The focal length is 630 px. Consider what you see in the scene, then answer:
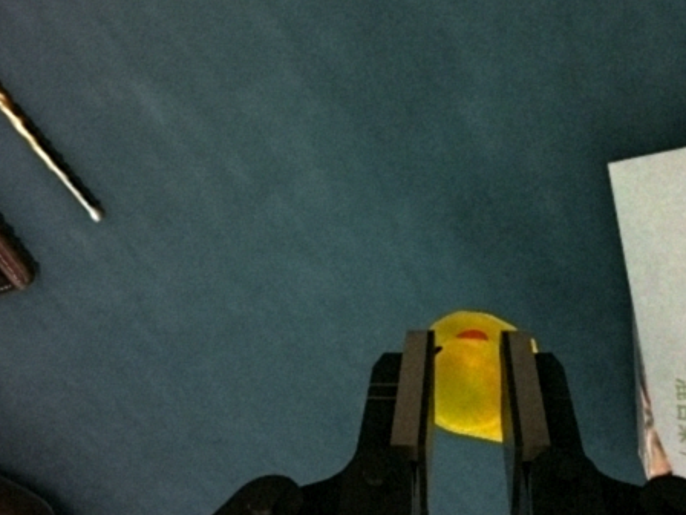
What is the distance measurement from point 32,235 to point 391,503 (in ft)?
0.70

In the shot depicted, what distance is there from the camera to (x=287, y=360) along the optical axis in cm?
28.9

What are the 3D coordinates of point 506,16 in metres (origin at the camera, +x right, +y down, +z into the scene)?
(0.054, -0.080, 0.197)

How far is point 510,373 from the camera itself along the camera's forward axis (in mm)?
132

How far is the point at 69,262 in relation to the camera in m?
0.28

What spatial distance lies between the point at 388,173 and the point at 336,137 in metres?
0.02

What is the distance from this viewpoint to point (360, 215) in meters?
0.24

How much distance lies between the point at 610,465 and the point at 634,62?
195 mm

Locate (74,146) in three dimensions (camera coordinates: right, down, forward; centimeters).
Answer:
(-9.4, -4.2, 25.0)

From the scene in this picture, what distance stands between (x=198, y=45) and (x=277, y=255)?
84 mm

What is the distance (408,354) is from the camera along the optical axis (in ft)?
0.46

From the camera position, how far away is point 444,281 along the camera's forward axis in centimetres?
25.5

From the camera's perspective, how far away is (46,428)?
33.2 cm

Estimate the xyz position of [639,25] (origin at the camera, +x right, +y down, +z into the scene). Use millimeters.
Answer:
(98, -77, 190)

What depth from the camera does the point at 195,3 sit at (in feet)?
0.70

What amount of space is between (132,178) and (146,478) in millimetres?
164

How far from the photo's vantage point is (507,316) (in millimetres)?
259
